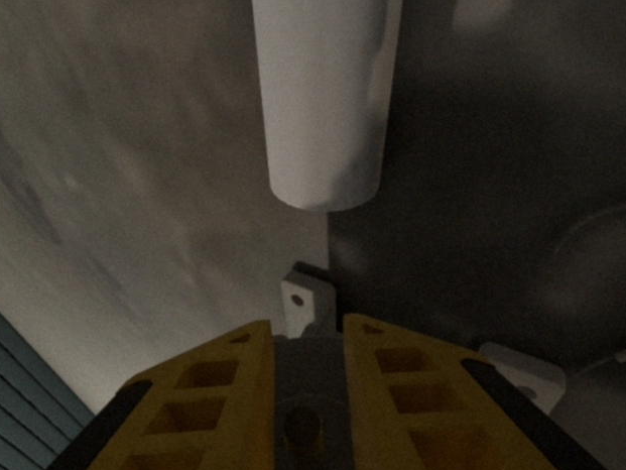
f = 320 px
Depth-wise, the point at (428, 115) exceeds the white cylinder seen at (307, 38) by 3.6 cm.
The depth offset of the point at (207, 329) relative to the point at (569, 304) is 20.6 cm.
As the crow flies, the white cylinder seen at (307, 38) to the point at (474, 227) is 9.6 cm.
The distance between the lens and the point at (392, 266) is 16.5 cm.
As far as I can tell, the point at (574, 126) is 9.9 cm from the camera.
